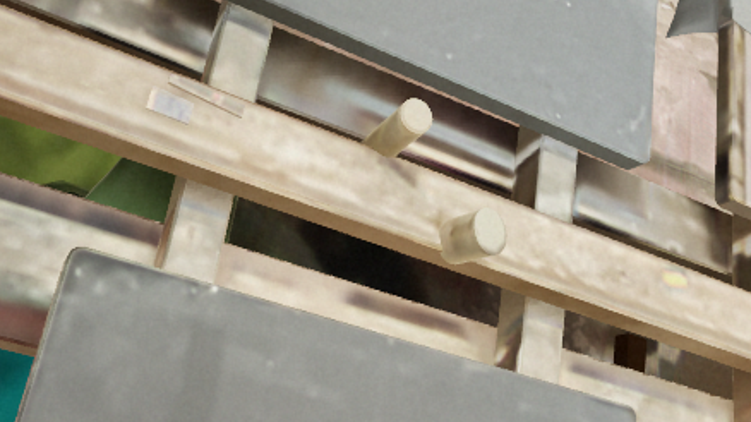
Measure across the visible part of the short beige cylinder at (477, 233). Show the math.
Physical size ~ 4.3 cm
Opposite edges: (441, 243), (505, 227)
Size in pixels = sqrt((505 - 441)**2 + (243 - 227)**2) = 66 px
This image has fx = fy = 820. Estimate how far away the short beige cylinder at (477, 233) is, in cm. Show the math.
Depth = focal length * physical size / size in pixels = 820 * 4.3 / 66 = 53.4 cm
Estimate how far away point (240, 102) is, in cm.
50.2
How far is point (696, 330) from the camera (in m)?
0.611
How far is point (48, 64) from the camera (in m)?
0.458
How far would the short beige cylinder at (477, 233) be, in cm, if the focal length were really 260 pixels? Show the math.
Depth = focal length * physical size / size in pixels = 260 * 4.3 / 66 = 16.9 cm
